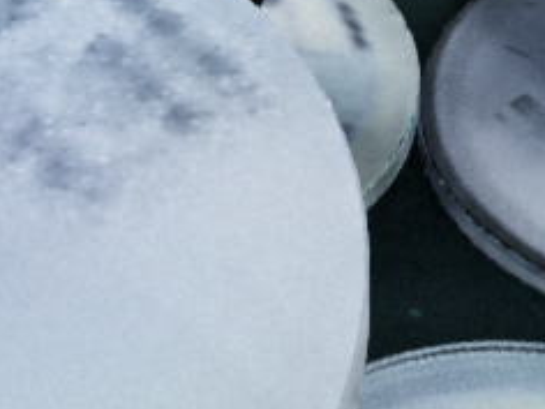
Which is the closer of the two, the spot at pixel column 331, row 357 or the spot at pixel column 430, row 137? spot at pixel column 331, row 357
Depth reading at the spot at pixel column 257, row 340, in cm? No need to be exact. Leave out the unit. 23
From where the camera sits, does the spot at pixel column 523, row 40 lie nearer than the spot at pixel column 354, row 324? No.
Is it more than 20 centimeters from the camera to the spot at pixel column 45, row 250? Yes.
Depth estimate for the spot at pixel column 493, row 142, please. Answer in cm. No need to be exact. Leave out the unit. 62
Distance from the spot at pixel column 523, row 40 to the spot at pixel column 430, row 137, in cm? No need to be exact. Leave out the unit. 6
